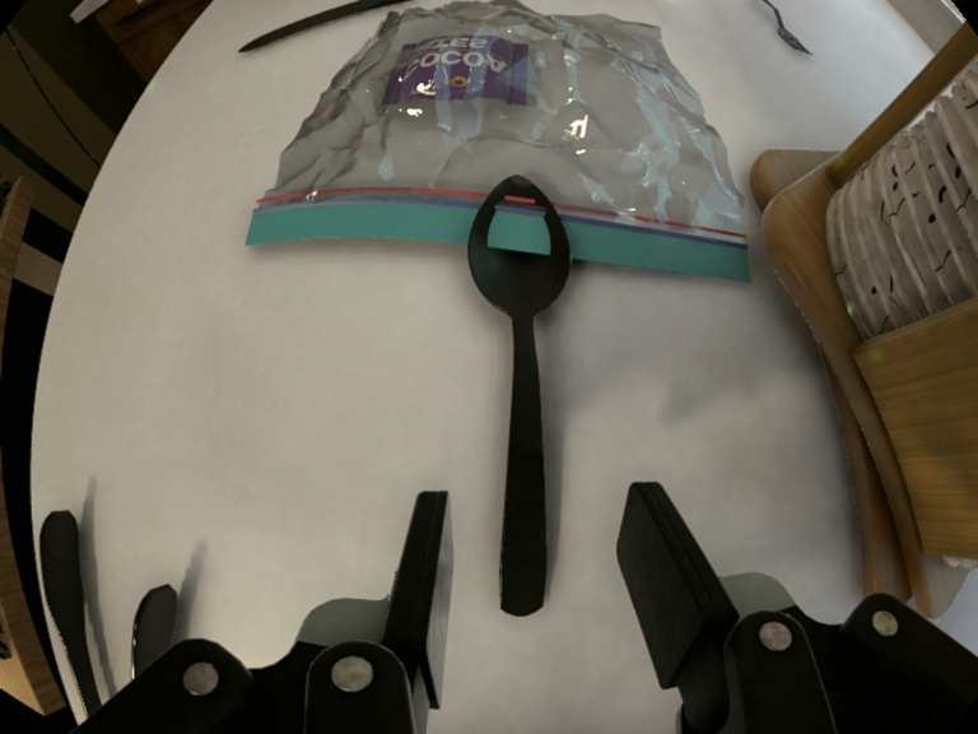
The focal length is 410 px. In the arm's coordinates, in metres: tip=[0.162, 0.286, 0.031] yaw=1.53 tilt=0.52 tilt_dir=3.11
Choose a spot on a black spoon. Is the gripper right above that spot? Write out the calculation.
Black spoon: pixel (506, 275)
Spot straight below the gripper: (528, 506)
Offset right in the picture ~ -0.006 m
Offset up in the picture ~ 0.069 m
Picture right, in the arm's axes = (cos(yaw), sin(yaw)) = (cos(1.53), sin(1.53)) = (0.041, 0.999)
Picture up, in the arm's axes = (-sin(yaw), cos(yaw)) = (-0.999, 0.041)
Move = offset right * picture right + offset up * picture up = -0.006 * (0.041, 0.999) + 0.069 * (-0.999, 0.041) = (-0.069, -0.003) m
Target = tip + move = (0.162, 0.286) + (-0.069, -0.003) = (0.093, 0.283) m
Distance to move = sqrt((-0.069)**2 + (-0.003)**2) = 0.069 m
Lined up (within 0.02 m)? 0.069 >= 0.02, so no
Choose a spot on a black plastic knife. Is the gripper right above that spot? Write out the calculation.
Black plastic knife: pixel (283, 32)
Spot straight below the gripper: (528, 506)
Offset right in the picture ~ -0.135 m
Offset up in the picture ~ 0.243 m
Picture right, in the arm's axes = (cos(yaw), sin(yaw)) = (cos(1.53), sin(1.53)) = (0.041, 0.999)
Picture up, in the arm's axes = (-sin(yaw), cos(yaw)) = (-0.999, 0.041)
Move = offset right * picture right + offset up * picture up = -0.135 * (0.041, 0.999) + 0.243 * (-0.999, 0.041) = (-0.248, -0.125) m
Target = tip + move = (0.162, 0.286) + (-0.248, -0.125) = (-0.086, 0.161) m
Distance to move = sqrt((-0.248)**2 + (-0.125)**2) = 0.278 m
Lined up (within 0.02 m)? 0.278 >= 0.02, so no
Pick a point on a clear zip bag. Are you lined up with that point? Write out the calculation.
Clear zip bag: pixel (445, 121)
Spot straight below the gripper: (528, 506)
Offset right in the picture ~ -0.027 m
Offset up in the picture ~ 0.123 m
Picture right, in the arm's axes = (cos(yaw), sin(yaw)) = (cos(1.53), sin(1.53)) = (0.041, 0.999)
Picture up, in the arm's axes = (-sin(yaw), cos(yaw)) = (-0.999, 0.041)
Move = offset right * picture right + offset up * picture up = -0.027 * (0.041, 0.999) + 0.123 * (-0.999, 0.041) = (-0.124, -0.022) m
Target = tip + move = (0.162, 0.286) + (-0.124, -0.022) = (0.038, 0.264) m
Distance to move = sqrt((-0.124)**2 + (-0.022)**2) = 0.126 m
Lined up (within 0.02 m)? 0.126 >= 0.02, so no
